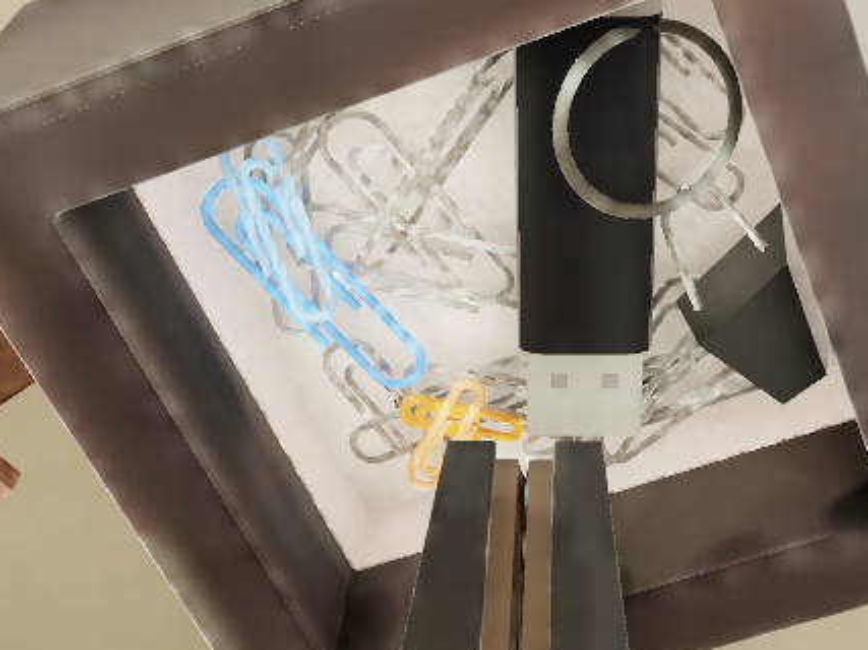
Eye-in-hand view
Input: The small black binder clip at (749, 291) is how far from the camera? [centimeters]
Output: about 16.2 cm
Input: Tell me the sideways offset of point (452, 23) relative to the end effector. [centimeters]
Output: left by 0.6 cm
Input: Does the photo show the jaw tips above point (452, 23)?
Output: no
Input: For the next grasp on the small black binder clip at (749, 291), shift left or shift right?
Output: right
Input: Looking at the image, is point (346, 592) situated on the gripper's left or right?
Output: left
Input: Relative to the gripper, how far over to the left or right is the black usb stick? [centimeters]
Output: right by 0.5 cm
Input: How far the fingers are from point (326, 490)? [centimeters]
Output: about 5.0 cm
